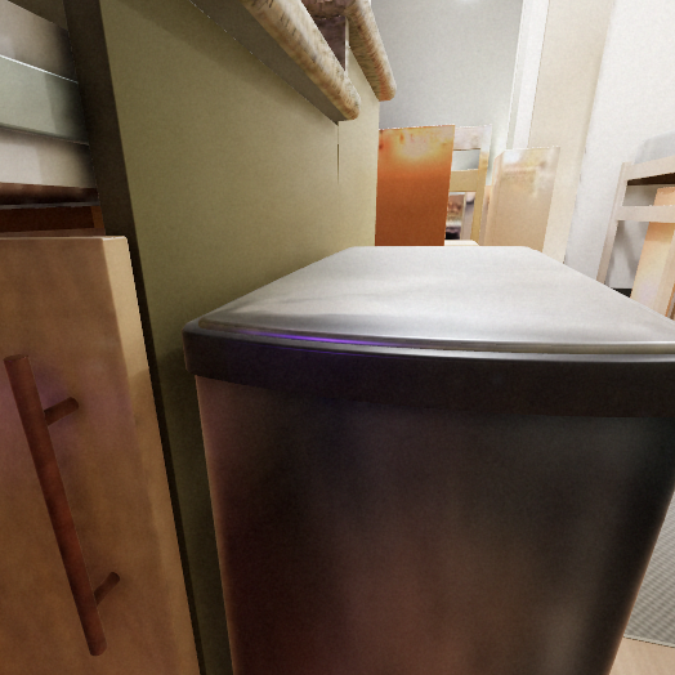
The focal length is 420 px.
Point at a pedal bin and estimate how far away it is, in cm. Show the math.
Location: (406, 513)
Endpoints: (213, 518), (664, 518)
Apparent span = 664 - 213 = 451 px
Real span ≈ 21.4 cm
Depth = focal length · real span / apparent span = 420 · 21.4 / 451 = 19.9 cm
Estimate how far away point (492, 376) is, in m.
0.158
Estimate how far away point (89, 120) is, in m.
0.200
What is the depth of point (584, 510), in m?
0.177
